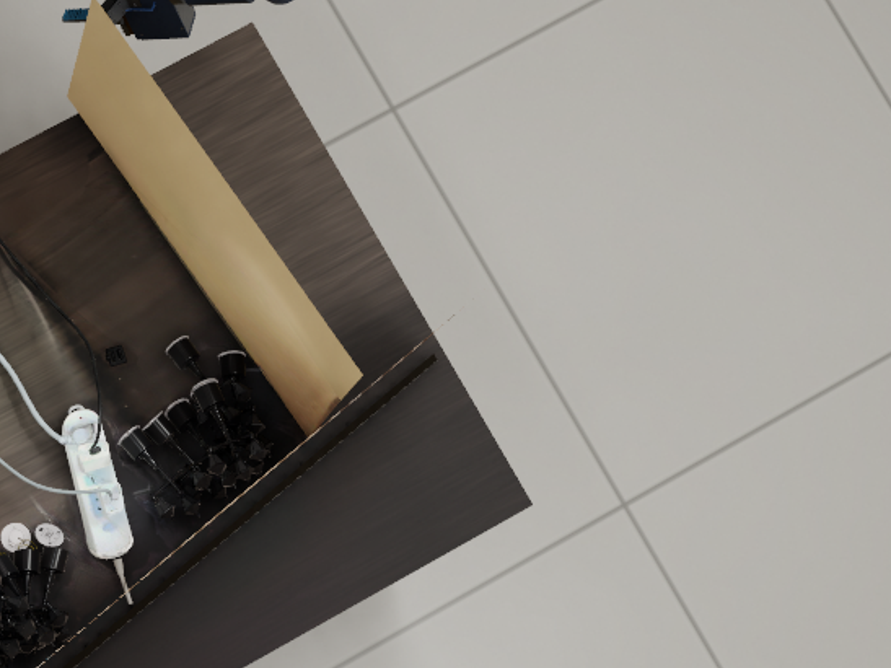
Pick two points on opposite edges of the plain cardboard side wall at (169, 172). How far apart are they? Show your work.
True span ≈ 56.0 cm
Endpoints: (79, 44), (335, 406)
Span in pixels = √((335 - 79)² + (406 - 44)²) = 443 px
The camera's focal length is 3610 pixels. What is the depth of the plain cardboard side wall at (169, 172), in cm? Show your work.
Distance = focal length · true span / span in pixels = 3610 · 56.0 / 443 = 456.3 cm
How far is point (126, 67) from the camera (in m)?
4.405
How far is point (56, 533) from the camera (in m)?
4.691
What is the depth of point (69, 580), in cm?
469.2
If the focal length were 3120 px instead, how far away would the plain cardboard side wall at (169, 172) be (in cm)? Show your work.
Distance = focal length · true span / span in pixels = 3120 · 56.0 / 443 = 394.4 cm
